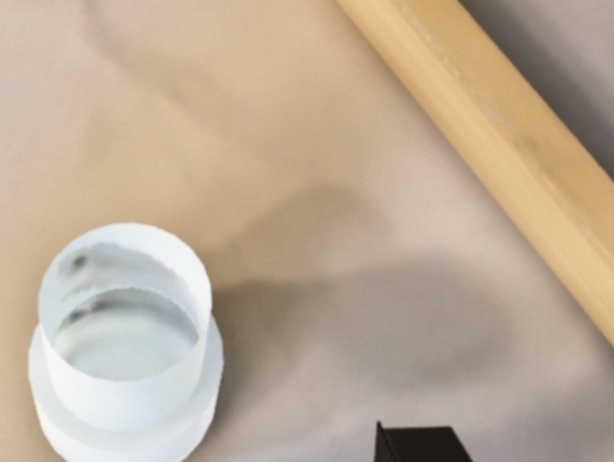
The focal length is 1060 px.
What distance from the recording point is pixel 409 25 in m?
0.251

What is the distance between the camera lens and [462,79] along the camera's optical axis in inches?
9.56

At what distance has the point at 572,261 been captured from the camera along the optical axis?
0.777ft

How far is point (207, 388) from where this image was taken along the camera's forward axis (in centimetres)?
19.9

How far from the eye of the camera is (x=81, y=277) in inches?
7.69

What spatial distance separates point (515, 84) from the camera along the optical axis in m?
0.244

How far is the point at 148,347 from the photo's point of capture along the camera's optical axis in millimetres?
223

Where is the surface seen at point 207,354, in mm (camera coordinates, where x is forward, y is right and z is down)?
(202, -19, 24)

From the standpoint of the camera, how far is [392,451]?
12.2cm

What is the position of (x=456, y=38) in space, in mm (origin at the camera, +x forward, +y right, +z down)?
(248, 32, -43)

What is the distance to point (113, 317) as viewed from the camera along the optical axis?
0.735ft
